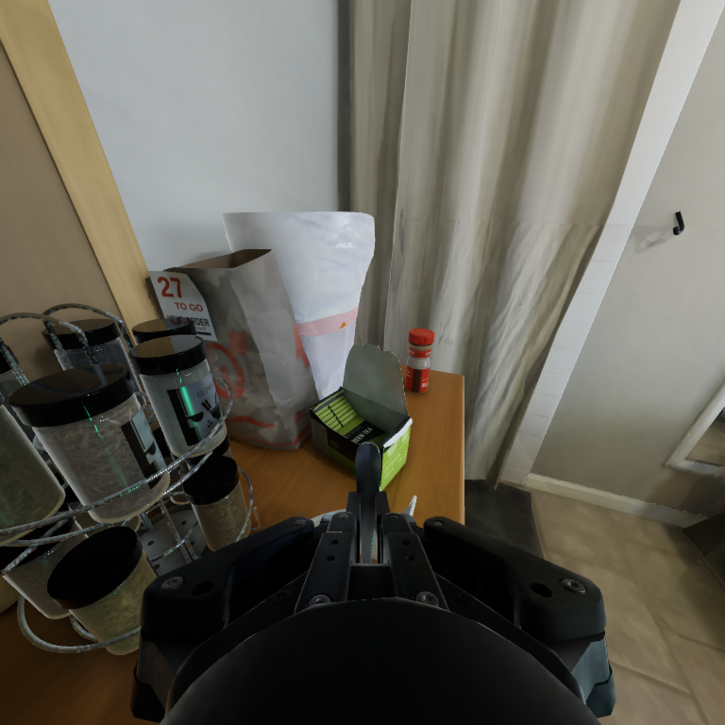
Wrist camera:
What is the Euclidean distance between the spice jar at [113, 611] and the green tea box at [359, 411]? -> Approx. 30.6 cm.
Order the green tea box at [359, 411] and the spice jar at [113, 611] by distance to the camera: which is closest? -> The spice jar.
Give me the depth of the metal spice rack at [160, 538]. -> Approx. 28.2 cm.
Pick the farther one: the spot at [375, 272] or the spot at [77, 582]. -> The spot at [375, 272].
